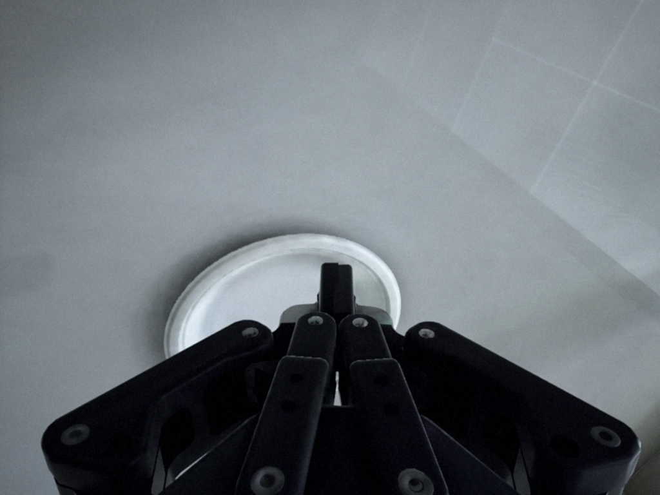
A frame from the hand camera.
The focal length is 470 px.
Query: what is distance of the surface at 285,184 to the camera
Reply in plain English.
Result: That's 10.1 in.
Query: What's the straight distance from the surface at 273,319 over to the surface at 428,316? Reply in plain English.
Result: Straight line: 4.8 in.
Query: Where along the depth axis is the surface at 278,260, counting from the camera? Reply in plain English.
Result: Somewhere near 11.2 in.
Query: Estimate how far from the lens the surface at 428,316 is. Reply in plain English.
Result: 14.2 in or so.
